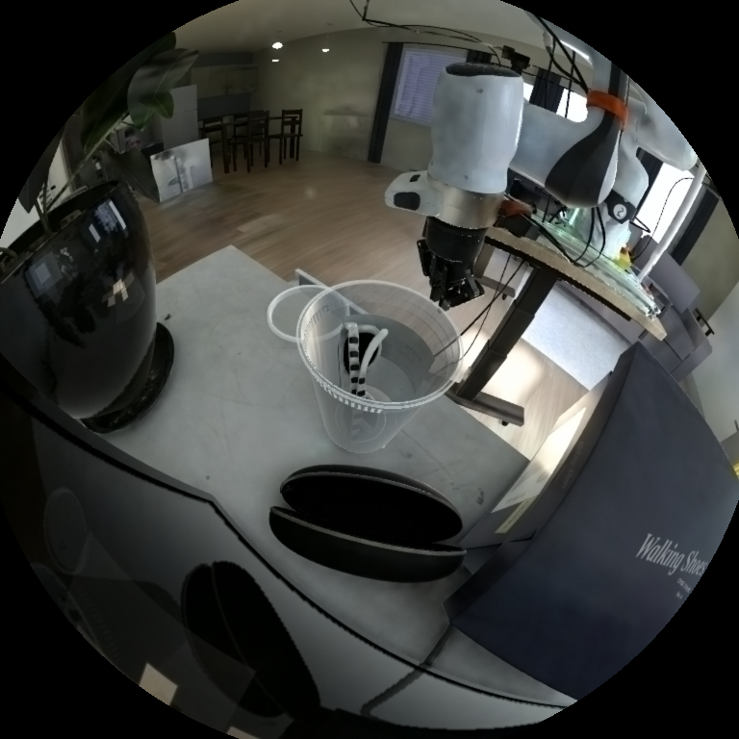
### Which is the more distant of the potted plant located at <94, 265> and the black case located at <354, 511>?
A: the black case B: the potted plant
A

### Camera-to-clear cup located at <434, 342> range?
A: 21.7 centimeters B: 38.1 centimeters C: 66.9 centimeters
A

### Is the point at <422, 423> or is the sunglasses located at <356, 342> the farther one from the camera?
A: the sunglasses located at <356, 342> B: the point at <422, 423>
B

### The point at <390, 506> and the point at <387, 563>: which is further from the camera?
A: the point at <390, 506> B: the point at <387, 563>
A

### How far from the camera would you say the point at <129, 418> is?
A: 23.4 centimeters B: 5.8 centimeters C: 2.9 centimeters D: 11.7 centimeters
A

